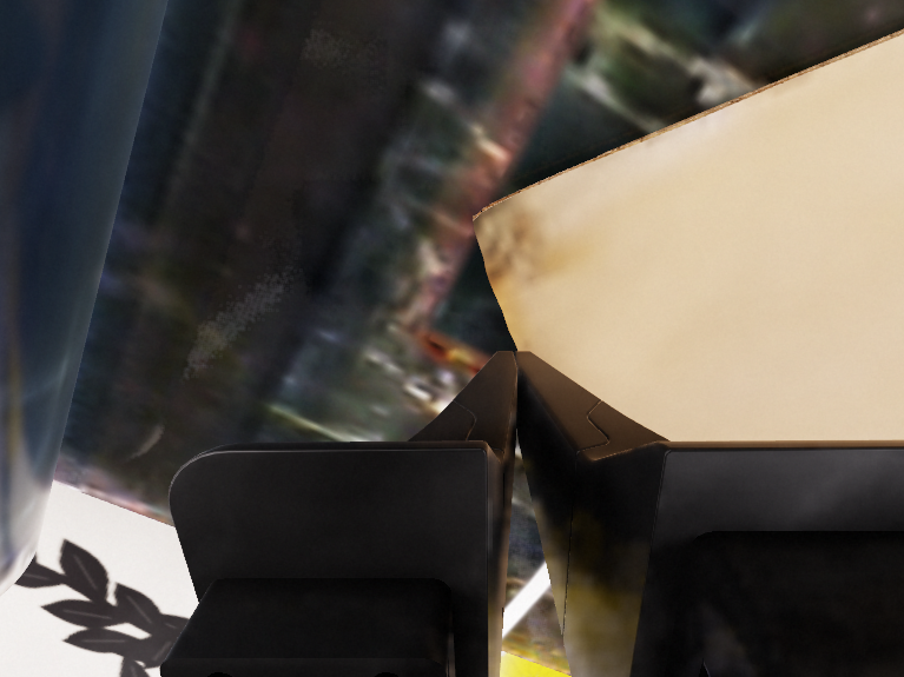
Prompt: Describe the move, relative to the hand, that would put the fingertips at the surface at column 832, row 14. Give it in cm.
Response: Approximately 7 centimetres right, 8 centimetres up and 2 centimetres forward.

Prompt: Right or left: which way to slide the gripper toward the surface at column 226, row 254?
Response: It's left for the surface at column 226, row 254.

